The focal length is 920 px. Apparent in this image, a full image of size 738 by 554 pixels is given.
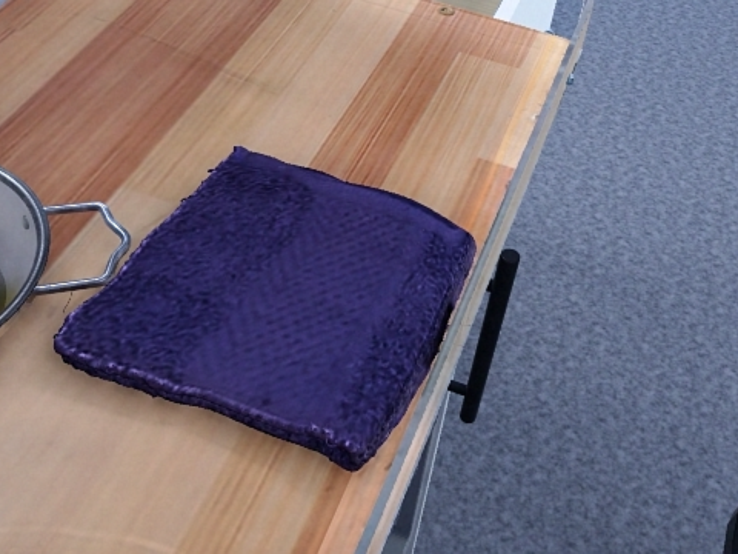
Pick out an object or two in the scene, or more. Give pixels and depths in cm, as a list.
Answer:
- purple cloth (289, 333): 30.1 cm

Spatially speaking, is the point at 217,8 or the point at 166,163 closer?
the point at 166,163

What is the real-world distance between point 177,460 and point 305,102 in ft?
0.589

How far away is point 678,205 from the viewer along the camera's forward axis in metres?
1.261

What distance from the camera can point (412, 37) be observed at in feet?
1.435

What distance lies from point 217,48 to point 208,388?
0.634 ft

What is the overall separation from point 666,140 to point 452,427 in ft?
2.040

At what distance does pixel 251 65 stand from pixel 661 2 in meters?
1.387

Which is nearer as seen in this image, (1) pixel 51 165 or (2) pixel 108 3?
(1) pixel 51 165

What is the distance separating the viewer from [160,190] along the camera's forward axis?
1.173 ft

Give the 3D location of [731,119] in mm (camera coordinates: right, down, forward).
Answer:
(563, -245, 1400)

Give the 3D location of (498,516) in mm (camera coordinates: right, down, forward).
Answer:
(133, 245, 932)

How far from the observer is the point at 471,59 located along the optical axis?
429 mm

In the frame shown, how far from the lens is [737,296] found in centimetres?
115.4

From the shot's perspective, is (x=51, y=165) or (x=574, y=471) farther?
(x=574, y=471)

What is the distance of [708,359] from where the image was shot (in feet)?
3.554

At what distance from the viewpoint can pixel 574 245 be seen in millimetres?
1195

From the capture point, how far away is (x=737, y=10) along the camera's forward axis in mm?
1614
